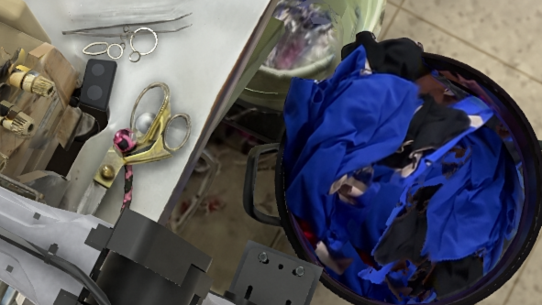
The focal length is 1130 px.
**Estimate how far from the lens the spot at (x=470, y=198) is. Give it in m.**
Maybe 1.50 meters.

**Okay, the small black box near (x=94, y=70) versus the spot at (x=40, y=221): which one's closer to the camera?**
The spot at (x=40, y=221) is nearer the lens.

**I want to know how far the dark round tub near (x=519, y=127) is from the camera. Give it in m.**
1.53 meters.

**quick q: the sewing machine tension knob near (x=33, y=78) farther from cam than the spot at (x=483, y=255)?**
Nope

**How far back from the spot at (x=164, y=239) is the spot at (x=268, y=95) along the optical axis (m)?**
Around 0.98 meters deeper.

